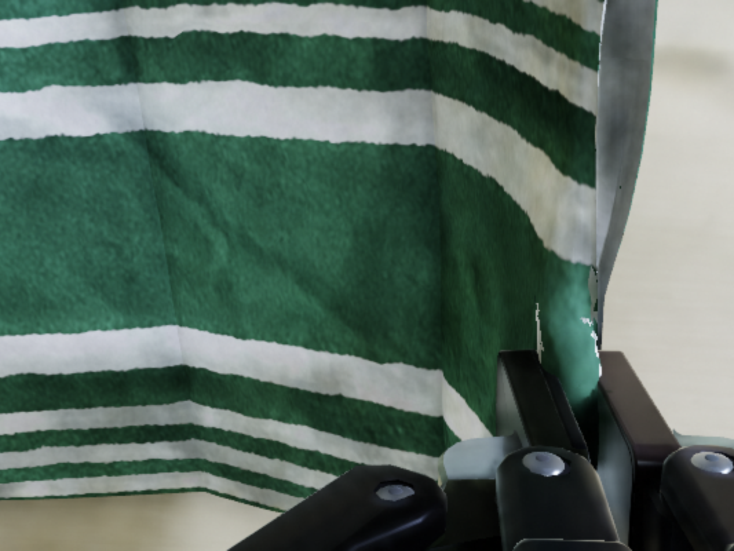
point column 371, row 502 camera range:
11.5 centimeters.
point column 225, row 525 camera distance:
31.9 centimeters.
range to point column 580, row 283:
16.1 centimeters.
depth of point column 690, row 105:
27.8 centimeters.
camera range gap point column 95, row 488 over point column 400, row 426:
4.5 centimeters.
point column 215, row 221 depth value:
26.8 centimeters.
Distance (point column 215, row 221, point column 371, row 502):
16.3 centimeters.
